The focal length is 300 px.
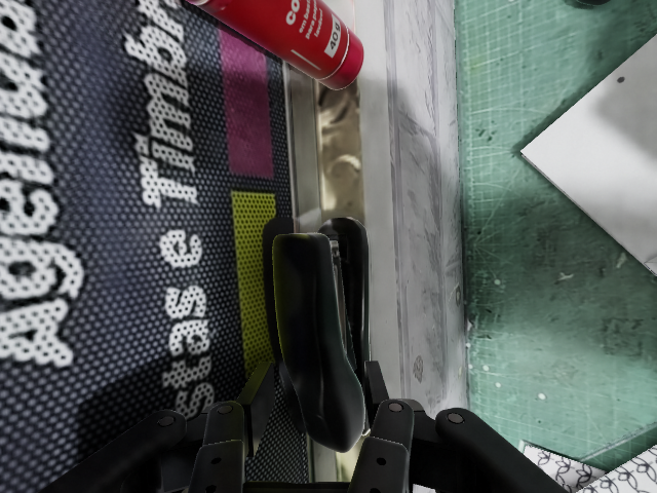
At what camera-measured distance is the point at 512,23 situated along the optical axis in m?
0.322

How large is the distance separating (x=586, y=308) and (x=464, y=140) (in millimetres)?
220

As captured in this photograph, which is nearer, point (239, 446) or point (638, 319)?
point (239, 446)

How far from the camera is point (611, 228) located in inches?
11.10

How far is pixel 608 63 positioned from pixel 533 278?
0.216 m

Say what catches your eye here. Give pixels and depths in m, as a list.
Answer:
- black stapler [308,298]: 0.136 m

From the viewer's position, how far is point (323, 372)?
0.141 meters

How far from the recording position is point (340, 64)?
15.3 centimetres

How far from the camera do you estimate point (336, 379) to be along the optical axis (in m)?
0.148

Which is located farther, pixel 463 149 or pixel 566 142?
pixel 463 149

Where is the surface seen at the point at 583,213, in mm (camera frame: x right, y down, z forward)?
(255, -33, 302)

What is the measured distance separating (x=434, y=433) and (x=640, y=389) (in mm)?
334

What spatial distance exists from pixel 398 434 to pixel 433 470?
0.020m

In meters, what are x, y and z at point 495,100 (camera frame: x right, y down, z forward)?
(0.186, -0.163, 0.337)

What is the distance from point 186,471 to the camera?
9.8 centimetres

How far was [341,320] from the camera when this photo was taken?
0.159 metres

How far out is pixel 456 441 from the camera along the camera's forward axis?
8.9 centimetres

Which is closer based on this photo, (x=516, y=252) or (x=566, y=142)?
(x=566, y=142)
